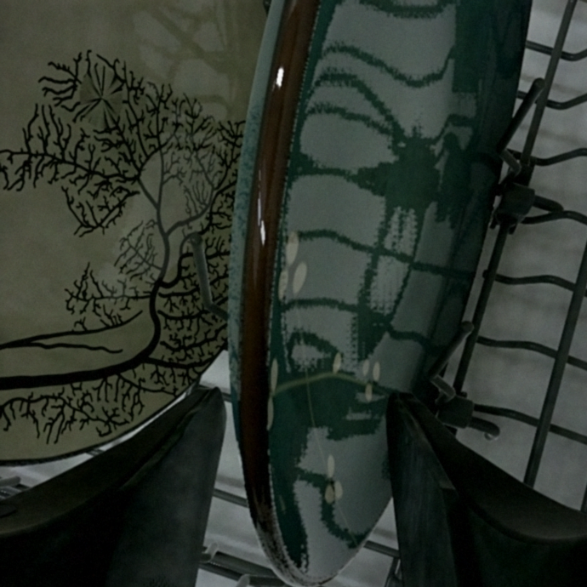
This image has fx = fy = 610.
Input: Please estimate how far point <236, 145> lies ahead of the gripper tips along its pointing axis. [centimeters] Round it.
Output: 13 cm
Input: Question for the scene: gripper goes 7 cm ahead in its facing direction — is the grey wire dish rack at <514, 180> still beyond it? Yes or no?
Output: Yes
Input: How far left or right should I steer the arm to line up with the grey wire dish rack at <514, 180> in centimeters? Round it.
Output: 9 cm to the right
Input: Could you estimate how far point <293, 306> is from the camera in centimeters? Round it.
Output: 14 cm
